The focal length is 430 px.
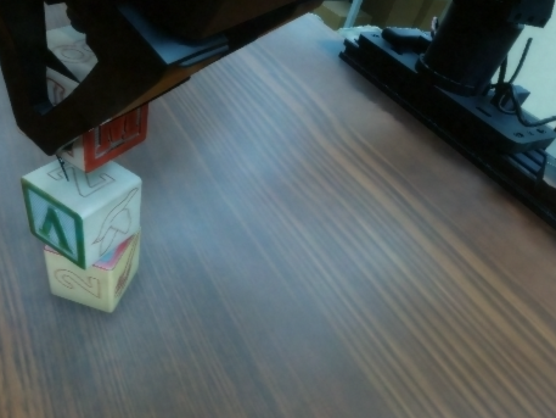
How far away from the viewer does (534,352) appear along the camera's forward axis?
0.771ft

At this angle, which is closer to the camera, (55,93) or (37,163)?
(55,93)

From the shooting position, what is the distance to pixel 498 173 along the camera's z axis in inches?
14.44

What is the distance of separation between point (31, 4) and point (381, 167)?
272mm

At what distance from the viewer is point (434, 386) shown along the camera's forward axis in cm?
20.0

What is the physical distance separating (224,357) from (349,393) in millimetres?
58

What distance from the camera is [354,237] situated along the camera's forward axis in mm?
267

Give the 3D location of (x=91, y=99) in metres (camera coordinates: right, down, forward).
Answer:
(-0.043, -0.025, 0.098)

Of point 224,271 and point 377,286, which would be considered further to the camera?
point 377,286

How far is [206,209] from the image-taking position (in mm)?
249

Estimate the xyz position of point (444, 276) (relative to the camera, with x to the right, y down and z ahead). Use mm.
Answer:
(100, 42, 262)

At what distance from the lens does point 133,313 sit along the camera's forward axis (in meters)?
0.184

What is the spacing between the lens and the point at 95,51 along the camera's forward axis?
0.082 m

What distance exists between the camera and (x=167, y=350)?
0.575ft

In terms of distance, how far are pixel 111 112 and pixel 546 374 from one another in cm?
24.5

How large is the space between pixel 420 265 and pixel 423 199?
0.073 m
